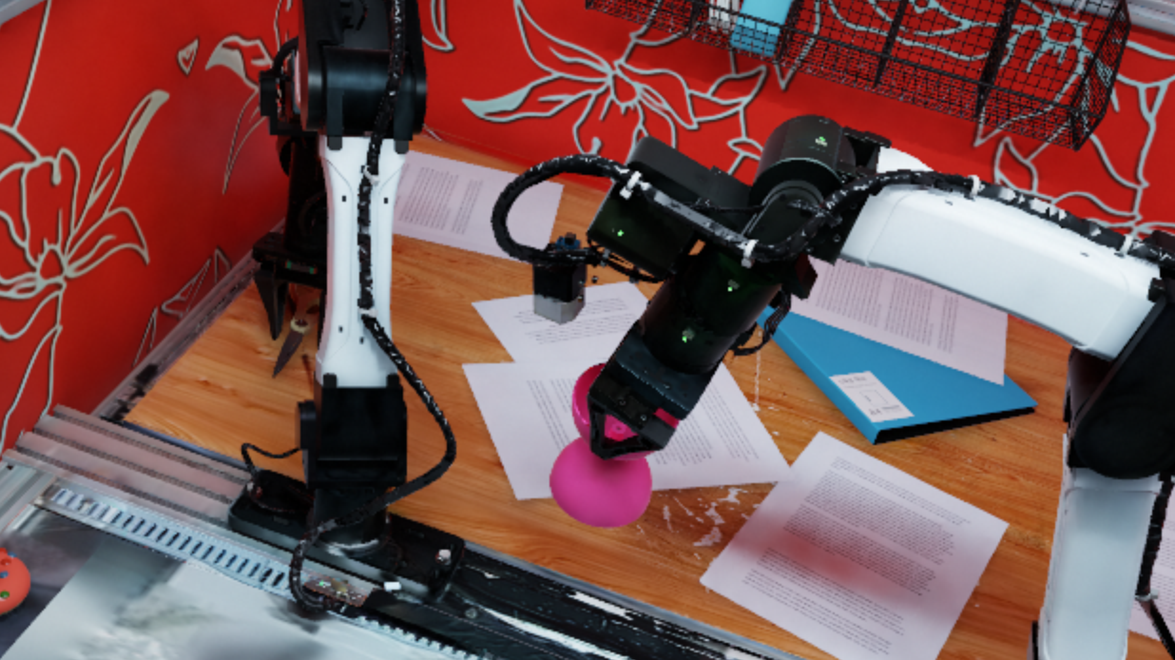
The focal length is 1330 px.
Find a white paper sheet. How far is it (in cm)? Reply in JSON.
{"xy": [881, 581], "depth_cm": 124.0}
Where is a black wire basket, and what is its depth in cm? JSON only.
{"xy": [1014, 0], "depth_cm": 137.3}
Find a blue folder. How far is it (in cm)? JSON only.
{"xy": [928, 396], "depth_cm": 145.4}
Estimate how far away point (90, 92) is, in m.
1.124
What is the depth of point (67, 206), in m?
1.151
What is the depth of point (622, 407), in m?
0.913
